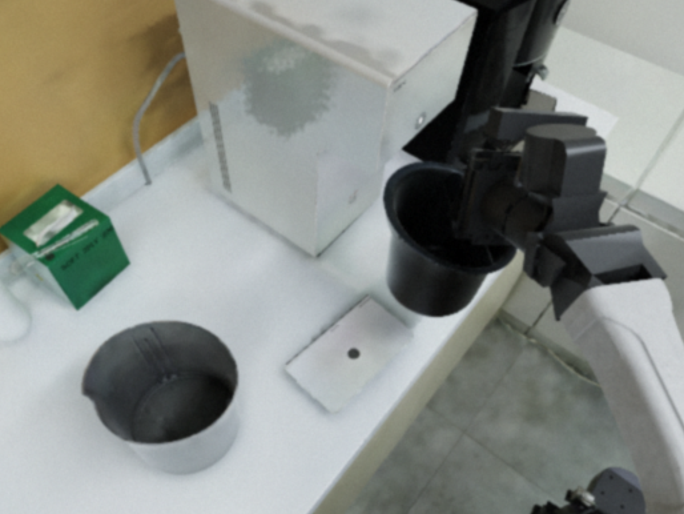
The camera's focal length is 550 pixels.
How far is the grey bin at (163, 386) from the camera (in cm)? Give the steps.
Real span ≈ 20.7 cm
Edges: (114, 335), (229, 449)
Apparent span = √((229 − 114)² + (449 − 335)²) = 162 px
Distance from the camera = focal length × real span / apparent span = 550 × 20.7 / 162 = 70.3 cm
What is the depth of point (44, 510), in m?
0.697
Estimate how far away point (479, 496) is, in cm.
154.7
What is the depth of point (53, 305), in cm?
85.8
